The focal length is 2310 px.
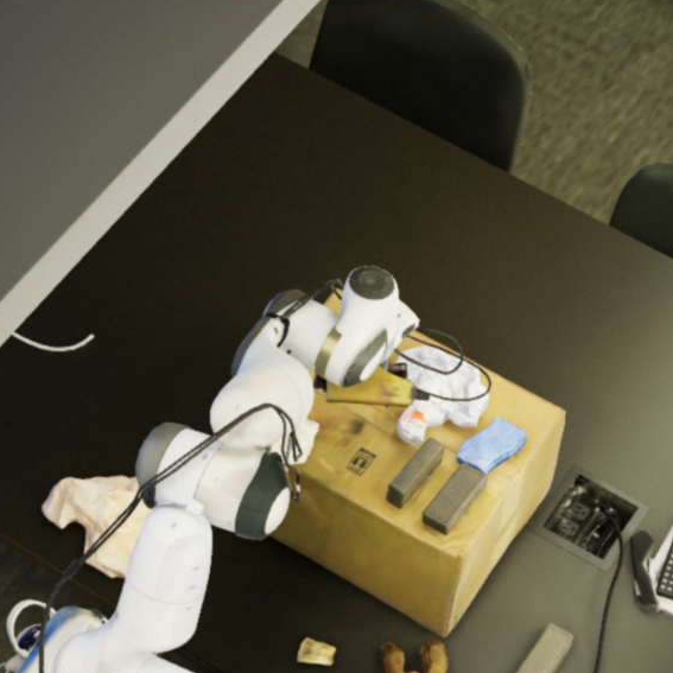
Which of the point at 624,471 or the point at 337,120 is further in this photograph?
the point at 337,120

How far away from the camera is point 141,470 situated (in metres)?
3.14

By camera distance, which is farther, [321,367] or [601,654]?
[601,654]

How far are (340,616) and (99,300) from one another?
2.613ft

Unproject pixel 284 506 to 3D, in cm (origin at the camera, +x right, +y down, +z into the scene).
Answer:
(-7.1, 22.9, 312.2)

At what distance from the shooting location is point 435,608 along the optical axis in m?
3.87

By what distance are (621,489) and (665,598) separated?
0.753ft

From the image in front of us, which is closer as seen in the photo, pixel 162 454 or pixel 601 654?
pixel 162 454

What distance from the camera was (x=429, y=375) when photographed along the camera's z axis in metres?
3.84

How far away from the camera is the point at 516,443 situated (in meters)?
3.82

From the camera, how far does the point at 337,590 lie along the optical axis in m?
3.97

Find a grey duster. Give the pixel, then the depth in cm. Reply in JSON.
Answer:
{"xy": [557, 647], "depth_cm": 389.3}

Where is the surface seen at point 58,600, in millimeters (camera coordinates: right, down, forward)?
(-573, 544, 4767)

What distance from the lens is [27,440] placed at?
4.12 meters

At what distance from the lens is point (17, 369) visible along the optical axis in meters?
4.21

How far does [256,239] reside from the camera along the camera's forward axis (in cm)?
441.4

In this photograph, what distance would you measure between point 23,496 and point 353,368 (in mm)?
890

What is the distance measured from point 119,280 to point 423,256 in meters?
0.58
